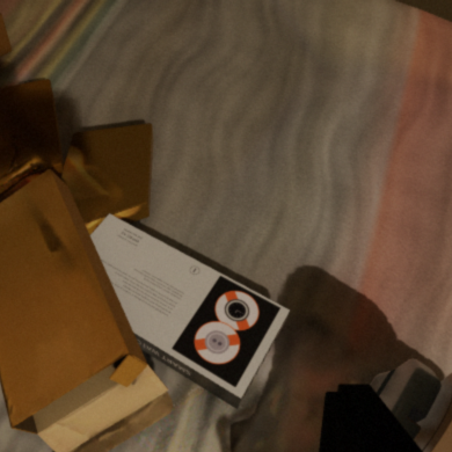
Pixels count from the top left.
how far sideways is the watch box seen at (232, 330) from the tool tip
Use cm. Positive means right.

6.4

how much further forward from fingertips to the watch box seen at (232, 330)
Use cm.

29.9

On which side, left or right, of the fingers is the open brown box seen at (72, 361)?

left

Measure the gap from the fingertips to the point at (210, 363). Use cm.

31.3

tcp to the open brown box seen at (72, 361) along the approach axis, how far
Use cm.

23.7

What side-to-side motion aligns the claw with the point at (37, 248), in cm? Use signs: + is right.

-10.5

How far must the end effector move forward until its tips are level with the point at (37, 248), in cm?

32.5

